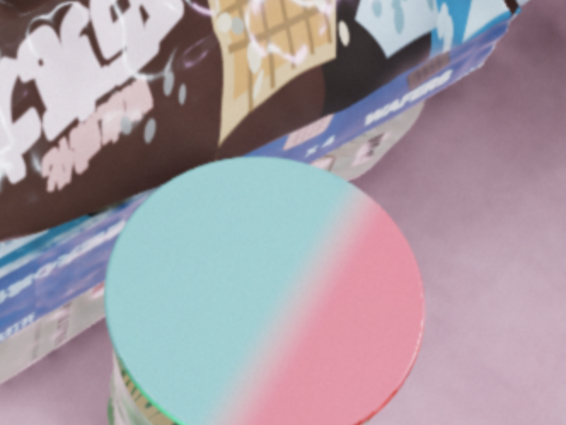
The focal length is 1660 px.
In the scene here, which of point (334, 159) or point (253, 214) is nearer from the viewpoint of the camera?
point (253, 214)

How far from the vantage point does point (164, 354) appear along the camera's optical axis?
35.0cm

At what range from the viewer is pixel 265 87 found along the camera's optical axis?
1.521 feet

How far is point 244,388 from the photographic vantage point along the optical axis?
1.144ft

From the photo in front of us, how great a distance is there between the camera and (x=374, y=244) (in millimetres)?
369

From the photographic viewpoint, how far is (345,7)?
480 millimetres

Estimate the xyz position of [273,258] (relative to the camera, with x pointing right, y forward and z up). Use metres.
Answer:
(-0.002, 0.364, -0.010)

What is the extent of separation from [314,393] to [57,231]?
136 millimetres

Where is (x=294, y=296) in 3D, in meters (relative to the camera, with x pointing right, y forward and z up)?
(0.002, 0.360, -0.018)

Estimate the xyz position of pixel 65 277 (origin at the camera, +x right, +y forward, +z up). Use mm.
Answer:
(-62, 486, -19)

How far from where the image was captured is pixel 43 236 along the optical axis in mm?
461

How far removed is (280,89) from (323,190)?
98mm

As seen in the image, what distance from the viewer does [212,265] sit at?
361 millimetres

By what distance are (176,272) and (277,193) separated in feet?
0.098

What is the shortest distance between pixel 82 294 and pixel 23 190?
0.097 meters

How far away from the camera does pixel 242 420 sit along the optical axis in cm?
34.5

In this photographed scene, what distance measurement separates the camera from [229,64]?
456 millimetres

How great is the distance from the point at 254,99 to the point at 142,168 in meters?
0.038

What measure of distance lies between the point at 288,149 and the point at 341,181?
14.1 cm
